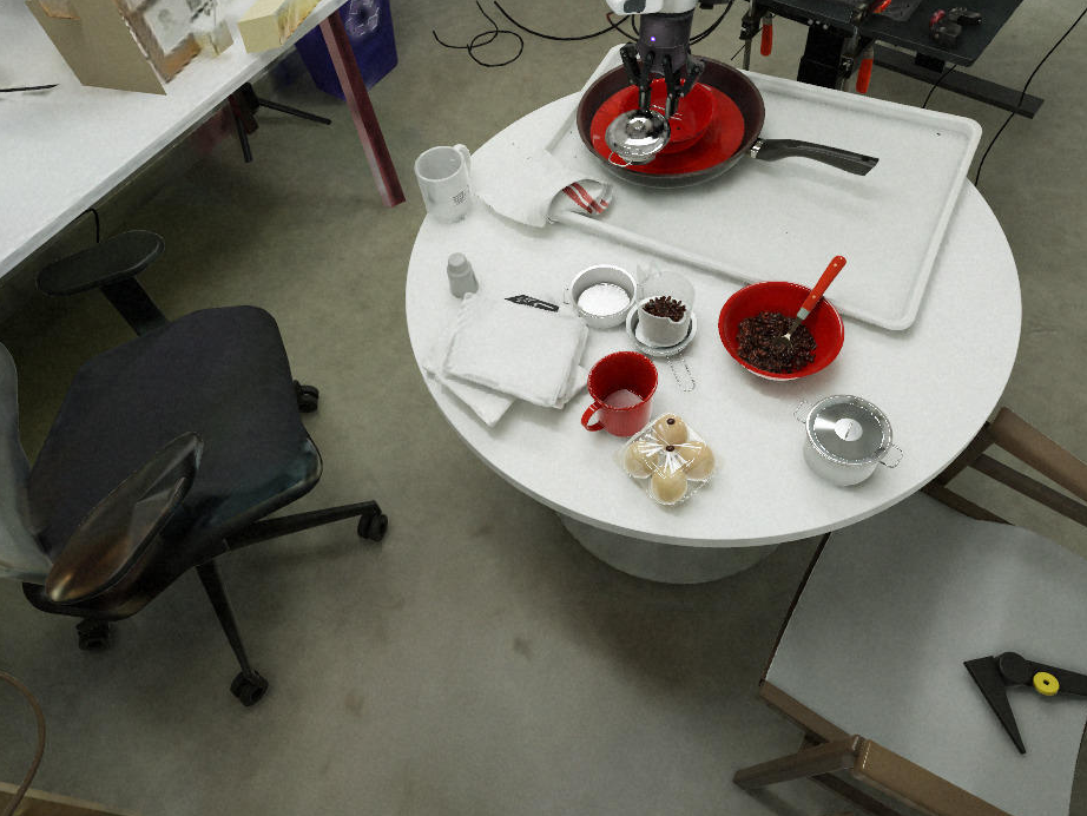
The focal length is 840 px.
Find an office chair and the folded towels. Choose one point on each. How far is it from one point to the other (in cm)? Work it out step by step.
Office chair: at (132, 459), depth ≈ 149.6 cm
Folded towels: at (495, 337), depth ≈ 117.5 cm
Difference across the image ≈ 68.4 cm
Depth difference = 149.6 - 117.5 = 32.1 cm
Straight-line distance = sqrt(difference across the image^2 + depth difference^2) = sqrt(68.4^2 + 32.1^2) = 75.6 cm
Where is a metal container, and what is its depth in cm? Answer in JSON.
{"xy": [608, 297], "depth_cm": 127.8}
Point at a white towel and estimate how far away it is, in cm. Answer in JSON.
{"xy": [524, 183], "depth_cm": 138.6}
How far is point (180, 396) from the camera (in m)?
1.555
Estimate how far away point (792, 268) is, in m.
1.259
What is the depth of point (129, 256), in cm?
154.8
